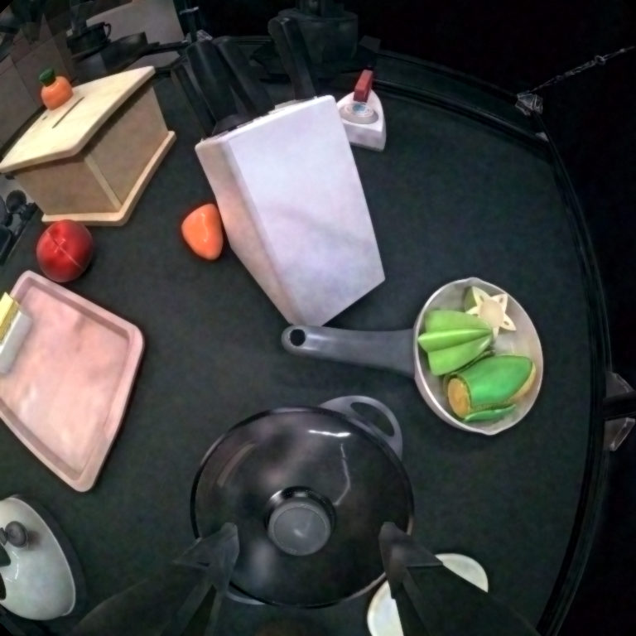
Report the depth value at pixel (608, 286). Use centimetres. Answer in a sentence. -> Pixel (608, 286) is at a depth of 24.1 centimeters.
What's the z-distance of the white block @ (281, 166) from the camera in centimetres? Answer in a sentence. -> The distance from the camera to the white block @ (281, 166) comes out to 14.2 centimeters.
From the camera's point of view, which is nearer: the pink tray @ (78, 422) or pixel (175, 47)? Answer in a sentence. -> For the pink tray @ (78, 422) versus pixel (175, 47), closer to the camera is the pink tray @ (78, 422).
